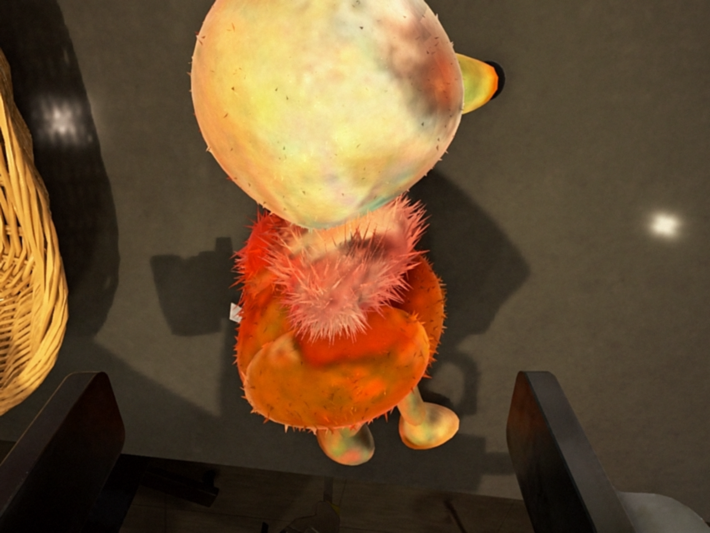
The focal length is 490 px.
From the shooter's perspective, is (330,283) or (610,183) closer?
(330,283)

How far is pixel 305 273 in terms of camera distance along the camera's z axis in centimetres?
15.8

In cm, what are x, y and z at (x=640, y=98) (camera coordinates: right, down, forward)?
(11.7, -6.8, 20.0)

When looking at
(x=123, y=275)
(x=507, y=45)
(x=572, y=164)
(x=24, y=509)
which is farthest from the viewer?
(x=123, y=275)

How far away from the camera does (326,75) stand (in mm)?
125

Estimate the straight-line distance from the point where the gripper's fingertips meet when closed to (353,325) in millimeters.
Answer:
36

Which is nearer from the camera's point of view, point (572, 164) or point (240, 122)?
point (240, 122)

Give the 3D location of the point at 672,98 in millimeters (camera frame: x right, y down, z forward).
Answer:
(130, -68, 200)

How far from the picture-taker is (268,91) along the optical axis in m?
0.13

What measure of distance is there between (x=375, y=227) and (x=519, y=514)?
1956 millimetres

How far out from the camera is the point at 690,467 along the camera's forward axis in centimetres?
30.9

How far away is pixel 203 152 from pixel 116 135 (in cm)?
3.6

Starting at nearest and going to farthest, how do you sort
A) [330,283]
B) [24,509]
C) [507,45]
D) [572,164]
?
1. [24,509]
2. [330,283]
3. [507,45]
4. [572,164]

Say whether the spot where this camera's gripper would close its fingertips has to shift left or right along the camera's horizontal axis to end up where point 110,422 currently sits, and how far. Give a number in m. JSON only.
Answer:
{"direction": "left", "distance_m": 0.043}

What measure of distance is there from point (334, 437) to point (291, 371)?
89 millimetres

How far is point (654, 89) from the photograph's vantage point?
0.20m

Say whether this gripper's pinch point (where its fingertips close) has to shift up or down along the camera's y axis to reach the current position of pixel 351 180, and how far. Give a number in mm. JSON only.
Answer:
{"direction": "up", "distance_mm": 48}

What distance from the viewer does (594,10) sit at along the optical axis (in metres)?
0.18

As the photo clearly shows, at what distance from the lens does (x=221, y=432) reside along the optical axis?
0.29m

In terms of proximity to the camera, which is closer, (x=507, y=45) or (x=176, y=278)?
(x=507, y=45)

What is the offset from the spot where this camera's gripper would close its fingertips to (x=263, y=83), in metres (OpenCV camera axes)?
(-0.015, -0.071, 0.010)

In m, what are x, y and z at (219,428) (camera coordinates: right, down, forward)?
(-0.080, 0.096, 0.289)

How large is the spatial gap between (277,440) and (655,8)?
0.28 metres

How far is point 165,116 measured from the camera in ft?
0.66

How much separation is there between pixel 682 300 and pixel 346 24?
22.2 centimetres

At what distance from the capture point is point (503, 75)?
17.0 centimetres

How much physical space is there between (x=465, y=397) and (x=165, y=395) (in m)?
0.17
